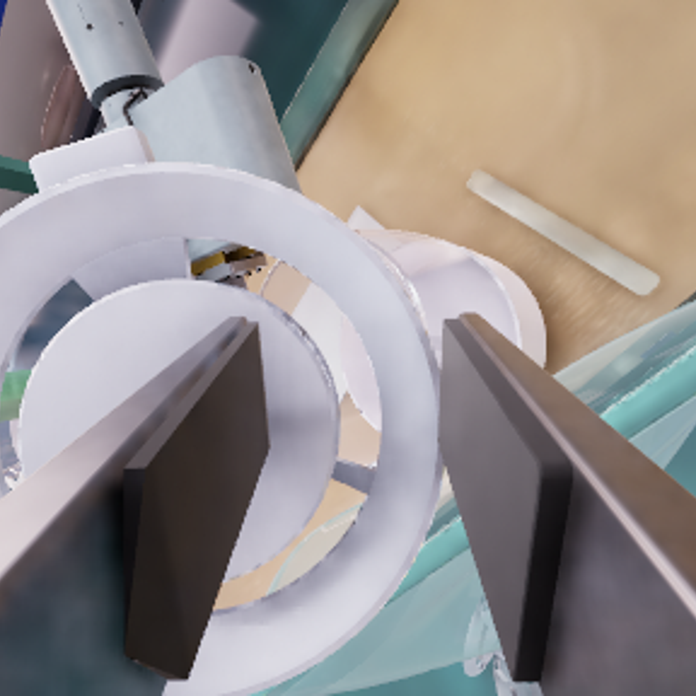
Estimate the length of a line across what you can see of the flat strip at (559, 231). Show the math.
Actual size ≈ 15.9 cm
Edge pixels: (471, 179), (652, 287)
Apparent size = √((652 - 471)² + (287 - 179)²) = 211 px
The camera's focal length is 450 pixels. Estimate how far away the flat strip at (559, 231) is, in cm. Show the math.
Depth = focal length · actual size / apparent size = 450 · 15.9 / 211 = 33.9 cm
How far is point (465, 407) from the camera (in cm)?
7.1
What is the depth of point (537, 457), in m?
0.042
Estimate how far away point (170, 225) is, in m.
0.105
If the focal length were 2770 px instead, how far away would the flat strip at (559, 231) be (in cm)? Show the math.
Depth = focal length · actual size / apparent size = 2770 · 15.9 / 211 = 208.7 cm
